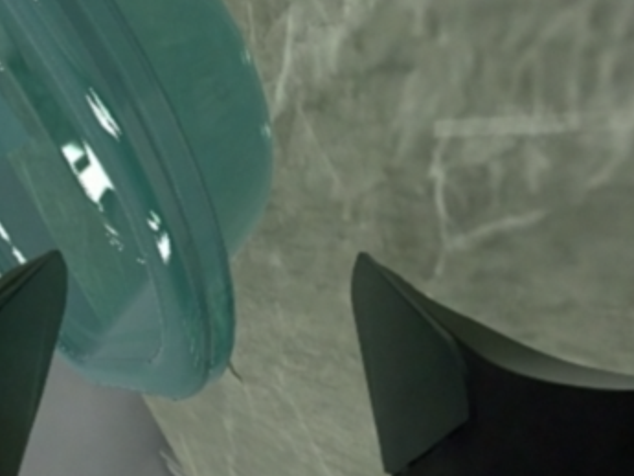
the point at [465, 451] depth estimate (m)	0.091
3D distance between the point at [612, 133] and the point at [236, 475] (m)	0.406
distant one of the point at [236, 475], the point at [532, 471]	point at [236, 475]
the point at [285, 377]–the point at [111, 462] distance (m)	0.417
